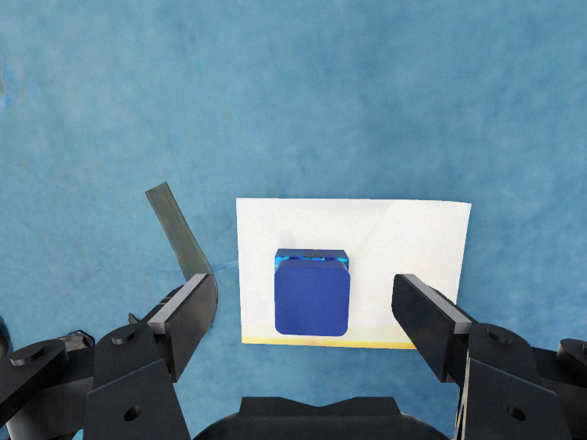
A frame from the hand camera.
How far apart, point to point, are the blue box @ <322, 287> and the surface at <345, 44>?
197 mm
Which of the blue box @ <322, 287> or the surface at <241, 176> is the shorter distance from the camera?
the blue box @ <322, 287>
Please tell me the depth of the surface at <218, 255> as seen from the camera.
217 mm
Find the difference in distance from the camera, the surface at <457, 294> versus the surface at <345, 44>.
34 mm
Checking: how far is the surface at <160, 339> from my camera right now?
65 mm
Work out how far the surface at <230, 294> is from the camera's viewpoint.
225 mm
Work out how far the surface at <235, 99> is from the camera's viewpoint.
191 mm
